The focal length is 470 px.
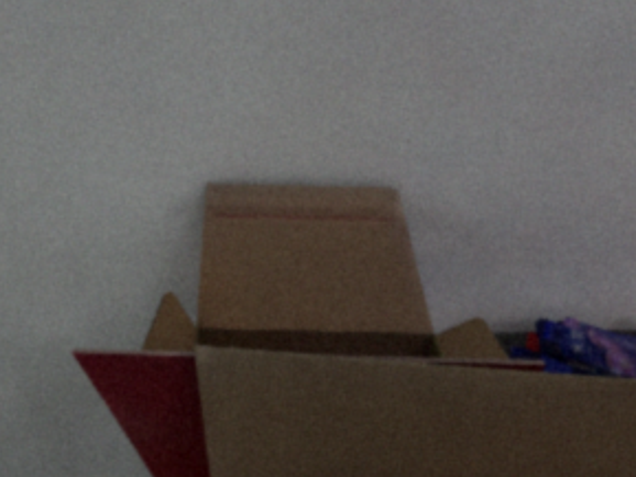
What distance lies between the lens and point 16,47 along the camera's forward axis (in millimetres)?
446

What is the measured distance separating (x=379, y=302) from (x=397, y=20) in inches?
11.05

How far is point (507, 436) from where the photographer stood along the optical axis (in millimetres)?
228

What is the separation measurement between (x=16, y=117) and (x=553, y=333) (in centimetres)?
65.5

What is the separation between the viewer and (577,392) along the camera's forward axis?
0.22 metres

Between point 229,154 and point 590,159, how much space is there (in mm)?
413

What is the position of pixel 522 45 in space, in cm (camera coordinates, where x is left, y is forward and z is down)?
(-21.1, 48.3, -20.6)

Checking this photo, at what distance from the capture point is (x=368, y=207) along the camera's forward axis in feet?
1.71

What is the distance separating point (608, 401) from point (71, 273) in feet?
1.84

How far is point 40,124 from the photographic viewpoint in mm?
486

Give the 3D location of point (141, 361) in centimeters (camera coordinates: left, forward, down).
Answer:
(8.8, 24.0, 5.8)

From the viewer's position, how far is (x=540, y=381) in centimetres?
21.8

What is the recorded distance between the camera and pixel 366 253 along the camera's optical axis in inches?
19.29

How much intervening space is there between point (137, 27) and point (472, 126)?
370 millimetres

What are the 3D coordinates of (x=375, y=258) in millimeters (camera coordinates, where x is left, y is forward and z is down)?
(-55, 488, 15)

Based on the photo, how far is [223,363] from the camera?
22.9cm

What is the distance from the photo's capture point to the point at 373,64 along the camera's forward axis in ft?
1.58

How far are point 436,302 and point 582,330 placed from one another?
16.7cm
